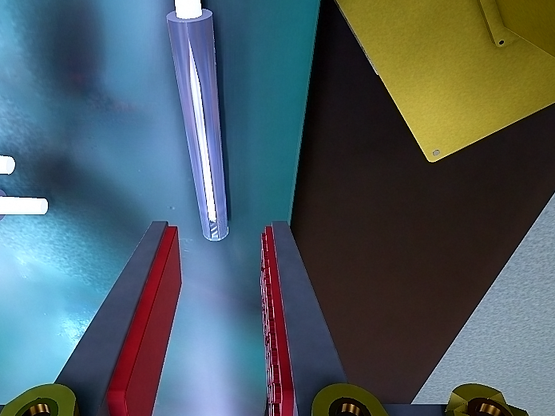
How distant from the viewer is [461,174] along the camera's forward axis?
3.814 feet

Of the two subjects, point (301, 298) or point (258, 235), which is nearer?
point (301, 298)

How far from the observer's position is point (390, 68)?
0.631 meters

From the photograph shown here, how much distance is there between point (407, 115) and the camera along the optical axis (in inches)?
27.29

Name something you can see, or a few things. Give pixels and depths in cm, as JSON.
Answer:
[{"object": "clear tube", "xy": [207, 160], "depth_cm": 16.7}]

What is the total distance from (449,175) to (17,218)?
115.7 centimetres

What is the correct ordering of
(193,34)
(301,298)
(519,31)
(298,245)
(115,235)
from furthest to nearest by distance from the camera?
(298,245) → (519,31) → (115,235) → (193,34) → (301,298)

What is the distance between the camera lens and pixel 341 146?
1068 mm

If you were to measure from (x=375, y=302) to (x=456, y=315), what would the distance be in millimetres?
349

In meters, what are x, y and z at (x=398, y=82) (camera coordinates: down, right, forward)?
(-0.209, 0.198, 0.648)

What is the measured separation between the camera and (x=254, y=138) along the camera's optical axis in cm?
17.5

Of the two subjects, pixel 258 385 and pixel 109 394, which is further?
pixel 258 385

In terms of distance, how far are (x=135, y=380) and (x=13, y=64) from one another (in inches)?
5.49

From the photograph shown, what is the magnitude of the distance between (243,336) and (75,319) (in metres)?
0.118

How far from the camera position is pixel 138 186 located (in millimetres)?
190

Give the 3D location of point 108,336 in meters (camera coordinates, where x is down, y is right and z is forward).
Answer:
(0.024, -0.032, 0.074)

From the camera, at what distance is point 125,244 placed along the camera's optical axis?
0.217 m

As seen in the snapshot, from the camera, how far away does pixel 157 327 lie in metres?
0.089
